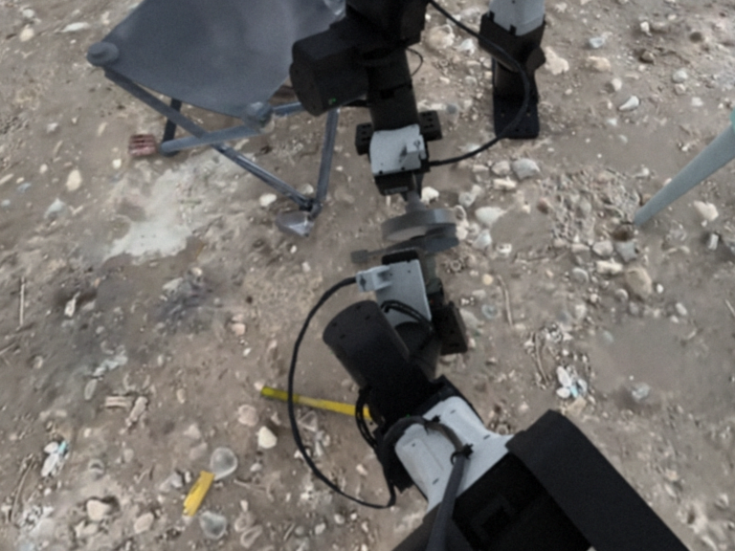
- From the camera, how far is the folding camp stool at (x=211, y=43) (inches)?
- 27.9 inches
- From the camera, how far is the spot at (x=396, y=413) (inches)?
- 17.6 inches
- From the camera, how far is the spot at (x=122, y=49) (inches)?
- 27.4 inches
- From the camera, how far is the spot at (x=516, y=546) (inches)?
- 8.1 inches
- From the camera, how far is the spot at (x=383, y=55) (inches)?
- 20.2 inches
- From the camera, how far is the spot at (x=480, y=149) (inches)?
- 20.6 inches
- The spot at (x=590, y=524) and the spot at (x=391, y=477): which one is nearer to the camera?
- the spot at (x=590, y=524)
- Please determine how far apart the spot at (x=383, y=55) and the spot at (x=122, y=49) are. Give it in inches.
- 15.1 inches
